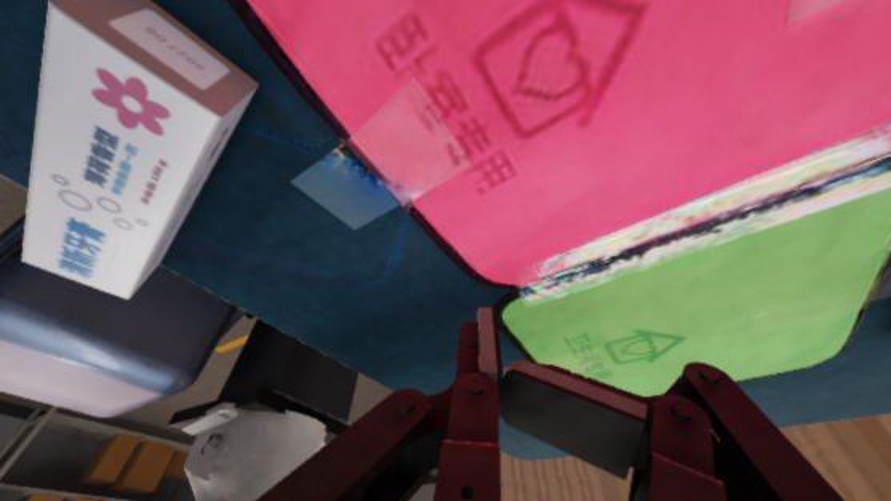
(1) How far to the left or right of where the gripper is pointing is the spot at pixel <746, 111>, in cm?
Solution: It comes to 13.9 cm right.
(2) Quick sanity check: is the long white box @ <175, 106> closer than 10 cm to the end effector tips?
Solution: Nope
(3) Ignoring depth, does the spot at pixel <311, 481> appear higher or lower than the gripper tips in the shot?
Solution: The spot at pixel <311, 481> is lower in the shot.
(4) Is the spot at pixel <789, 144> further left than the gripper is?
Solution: Nope
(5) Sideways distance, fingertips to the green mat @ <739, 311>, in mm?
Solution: Maybe 243 mm right.
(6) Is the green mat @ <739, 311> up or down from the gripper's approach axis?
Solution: Shift down.
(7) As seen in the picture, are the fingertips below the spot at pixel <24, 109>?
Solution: Yep.
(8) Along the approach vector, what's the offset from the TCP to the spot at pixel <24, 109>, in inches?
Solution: About 4.0 in along the axis.
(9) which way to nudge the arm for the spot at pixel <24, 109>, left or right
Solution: I'm going with left.
